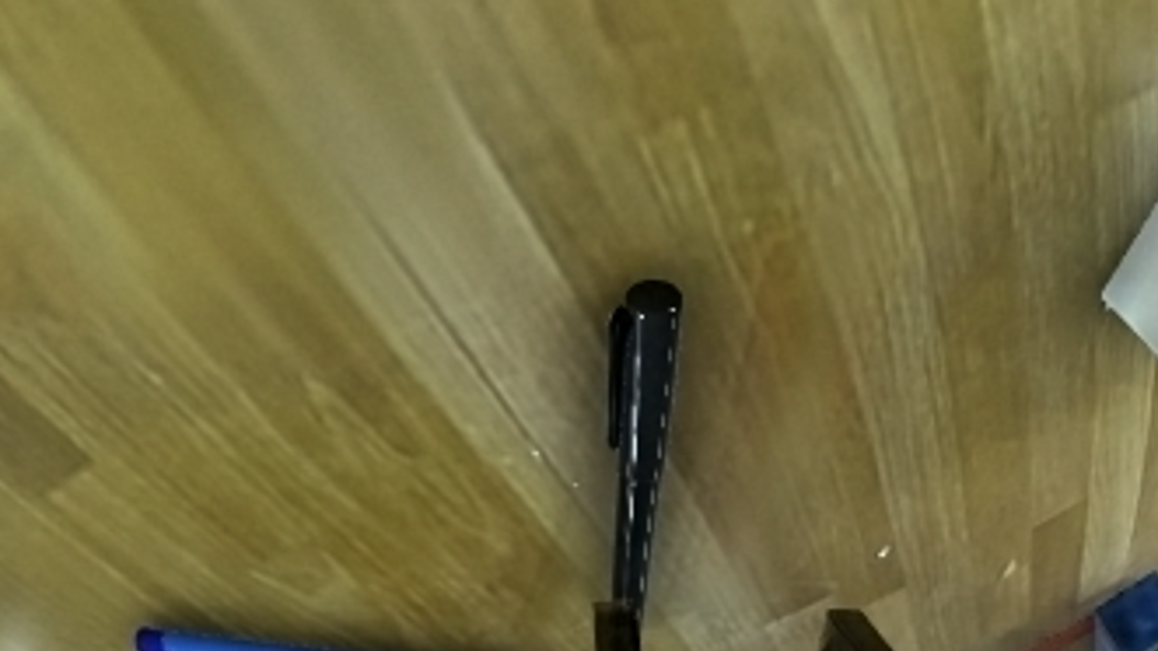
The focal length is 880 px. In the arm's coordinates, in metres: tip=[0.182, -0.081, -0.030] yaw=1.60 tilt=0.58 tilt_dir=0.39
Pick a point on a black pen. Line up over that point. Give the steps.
Black pen: pixel (634, 589)
Going straight down, the gripper lands at: (646, 449)
Error right in the image ≈ 0.003 m
Error up in the image ≈ -0.058 m
Image right, in the arm's axes = (cos(yaw), sin(yaw)) = (cos(1.60), sin(1.60)) = (-0.029, 1.000)
Image up, in the arm's axes = (-sin(yaw), cos(yaw)) = (-1.000, -0.029)
Move = error right × image right + error up × image up = 0.003 × (-0.029, 1.000) + (-0.058) × (-1.000, -0.029) = (0.058, 0.005) m
Target = tip + move = (0.182, -0.081) + (0.058, 0.005) = (0.240, -0.076) m
Distance to move = √(0.058² + 0.005²) = 0.058 m
Already lined up (within 0.02 m)? 0.058 ≥ 0.02, so no
